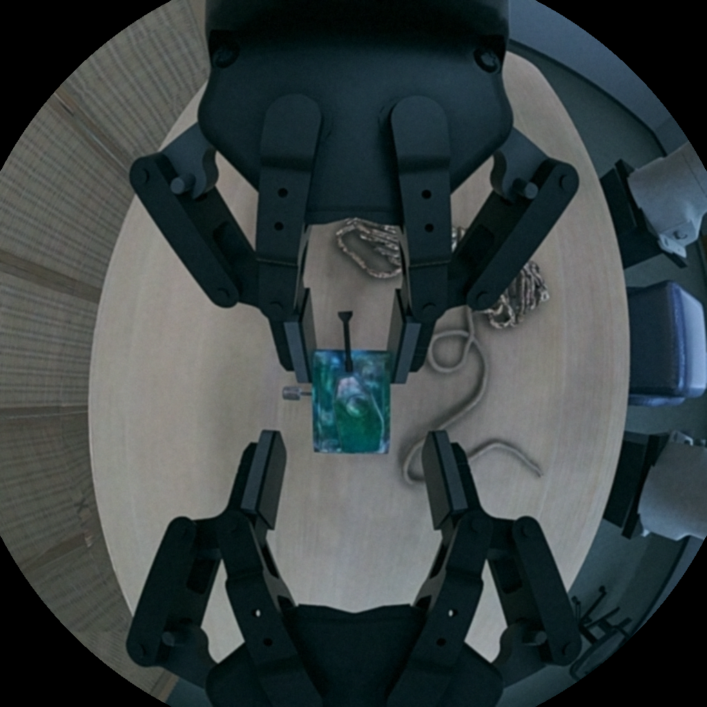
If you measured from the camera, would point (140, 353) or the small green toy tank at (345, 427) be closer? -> Pretty sure it's the small green toy tank at (345, 427).
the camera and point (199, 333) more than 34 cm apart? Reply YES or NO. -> NO
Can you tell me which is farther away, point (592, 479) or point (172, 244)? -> Probably point (592, 479).
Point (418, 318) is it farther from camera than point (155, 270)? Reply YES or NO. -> NO
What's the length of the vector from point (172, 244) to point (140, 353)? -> ~23.8 cm
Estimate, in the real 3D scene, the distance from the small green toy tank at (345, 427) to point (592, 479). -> Around 34.3 cm.
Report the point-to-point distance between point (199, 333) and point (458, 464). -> It's about 23.9 cm.
